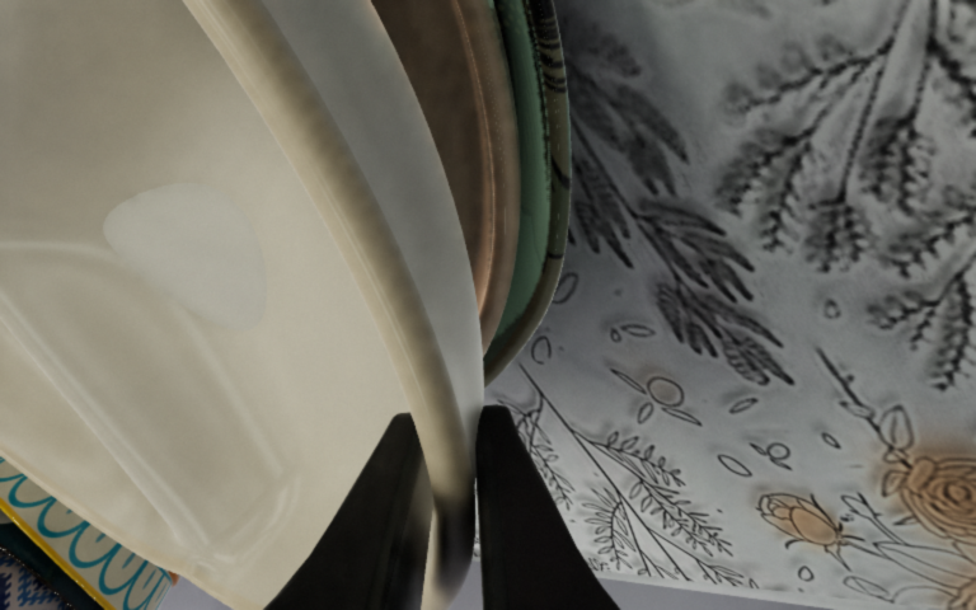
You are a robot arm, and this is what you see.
Left/right offset of the dark teal bowl near (x=13, y=548) with respect to the end effector? Reply in plain English.
Roughly 19.9 centimeters to the left for the dark teal bowl near (x=13, y=548).
By how much should the gripper move forward to bring its tips level with the dark teal bowl near (x=13, y=548)? Tell me briefly.
Around 17.5 centimeters to go.
